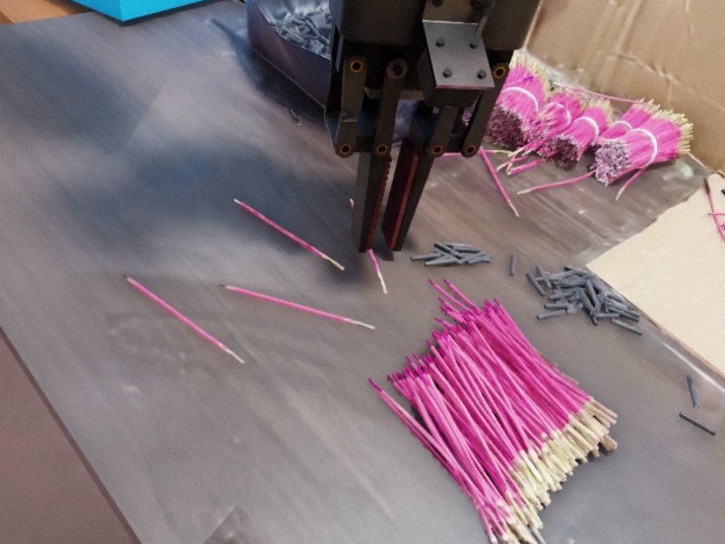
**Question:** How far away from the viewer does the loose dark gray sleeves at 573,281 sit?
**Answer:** 40.7 centimeters

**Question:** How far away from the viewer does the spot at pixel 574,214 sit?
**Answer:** 47.1 centimeters

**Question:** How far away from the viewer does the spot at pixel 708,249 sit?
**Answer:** 45.7 centimeters

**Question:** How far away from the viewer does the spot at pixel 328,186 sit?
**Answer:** 44.9 centimeters

